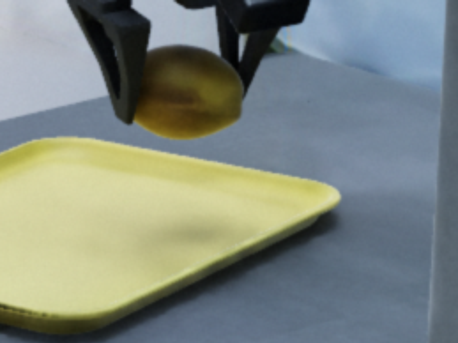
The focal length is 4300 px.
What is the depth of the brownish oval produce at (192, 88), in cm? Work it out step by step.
Actual span ≈ 5.3 cm
Edge pixels: (183, 139), (201, 47)
Span in the image = √((201 - 183)² + (139 - 47)²) = 94 px
Depth = focal length · actual span / span in the image = 4300 · 5.3 / 94 = 242.4 cm
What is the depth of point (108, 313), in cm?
231.3
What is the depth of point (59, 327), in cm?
231.8
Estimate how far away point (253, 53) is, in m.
2.440
